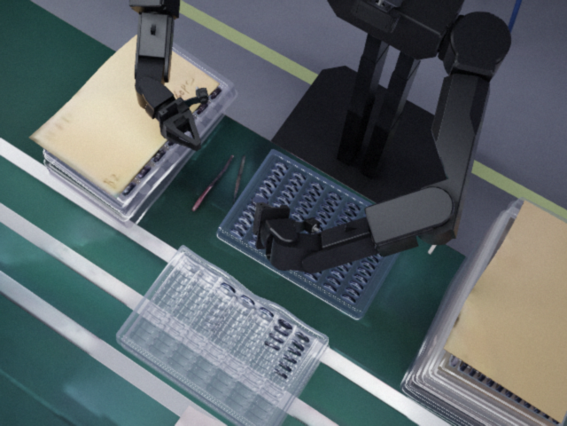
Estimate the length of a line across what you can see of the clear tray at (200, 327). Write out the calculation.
Physical span ≈ 42.2 cm
Edge pixels: (147, 292), (298, 391)
Span in the image = sqrt((298 - 147)^2 + (391 - 292)^2) = 181 px
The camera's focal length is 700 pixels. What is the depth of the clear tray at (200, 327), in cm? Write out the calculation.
Depth = focal length * physical span / span in the image = 700 * 42.2 / 181 = 163.2 cm
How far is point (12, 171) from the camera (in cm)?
185.3
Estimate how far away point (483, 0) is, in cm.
299.4
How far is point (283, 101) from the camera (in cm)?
279.9
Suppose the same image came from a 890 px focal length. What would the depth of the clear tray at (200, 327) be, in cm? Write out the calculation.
Depth = focal length * physical span / span in the image = 890 * 42.2 / 181 = 207.5 cm
